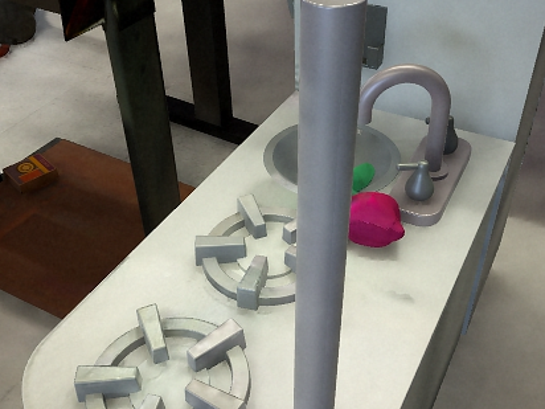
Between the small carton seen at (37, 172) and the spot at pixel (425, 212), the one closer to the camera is the spot at pixel (425, 212).
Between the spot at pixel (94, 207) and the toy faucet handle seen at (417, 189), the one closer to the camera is the toy faucet handle seen at (417, 189).
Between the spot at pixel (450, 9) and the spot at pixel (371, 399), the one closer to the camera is the spot at pixel (371, 399).
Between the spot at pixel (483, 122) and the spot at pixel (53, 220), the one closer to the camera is the spot at pixel (483, 122).
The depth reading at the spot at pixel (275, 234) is 65.8 cm.
